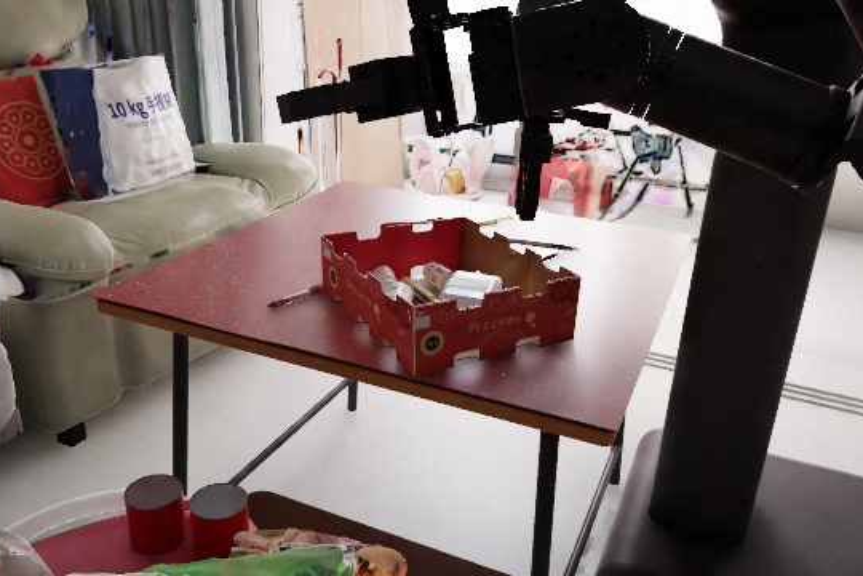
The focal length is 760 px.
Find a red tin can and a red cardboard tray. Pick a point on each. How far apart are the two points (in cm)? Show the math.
Red tin can: pixel (147, 525), depth ≈ 88.9 cm
Red cardboard tray: pixel (430, 341), depth ≈ 92.4 cm
Difference in the image plane ≈ 39.4 cm
Depth difference = 92.4 - 88.9 = 3.5 cm
Straight-line distance = sqrt(difference in the image plane^2 + depth difference^2) = sqrt(39.4^2 + 3.5^2) = 39.6 cm
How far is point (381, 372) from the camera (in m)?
0.959
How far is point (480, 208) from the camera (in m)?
1.617
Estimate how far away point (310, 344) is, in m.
1.004
